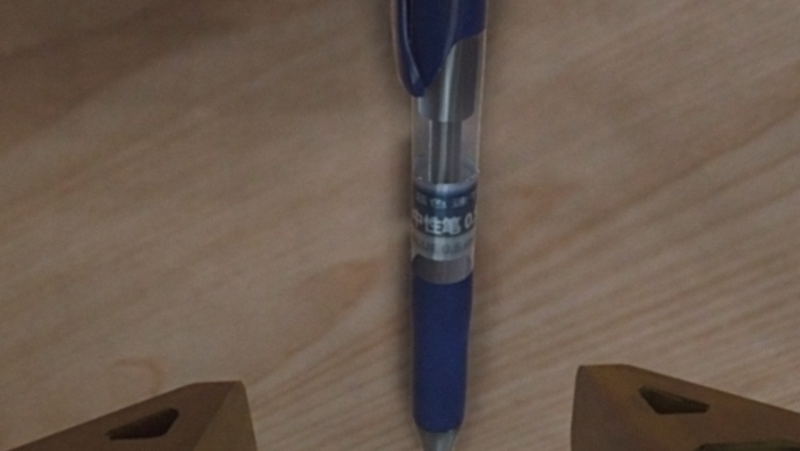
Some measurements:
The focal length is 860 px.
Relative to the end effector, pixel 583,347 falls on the right.
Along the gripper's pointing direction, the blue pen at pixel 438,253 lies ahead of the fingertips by 4.9cm.
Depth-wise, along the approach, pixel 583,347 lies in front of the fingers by 6.1cm.
